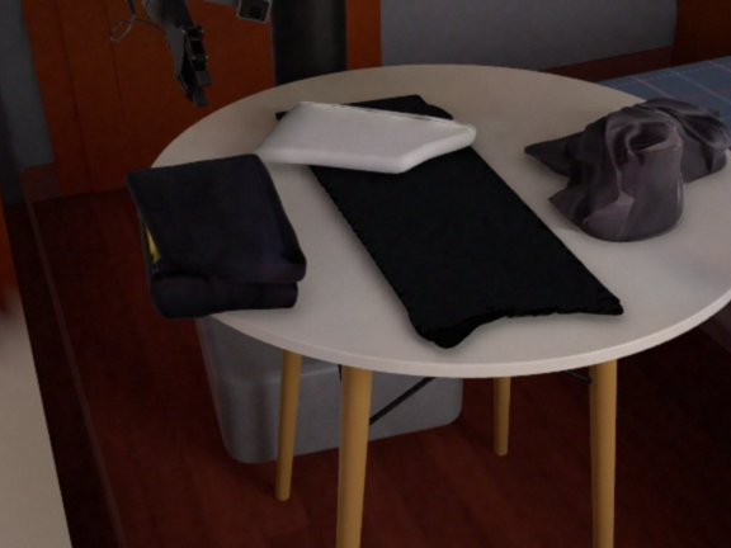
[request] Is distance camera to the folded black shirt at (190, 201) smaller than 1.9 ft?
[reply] nope
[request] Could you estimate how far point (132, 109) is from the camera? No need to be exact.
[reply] about 9 ft
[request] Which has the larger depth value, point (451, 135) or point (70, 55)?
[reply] point (70, 55)
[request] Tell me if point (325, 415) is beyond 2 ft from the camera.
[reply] yep
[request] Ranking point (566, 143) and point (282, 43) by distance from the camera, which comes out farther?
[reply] point (282, 43)
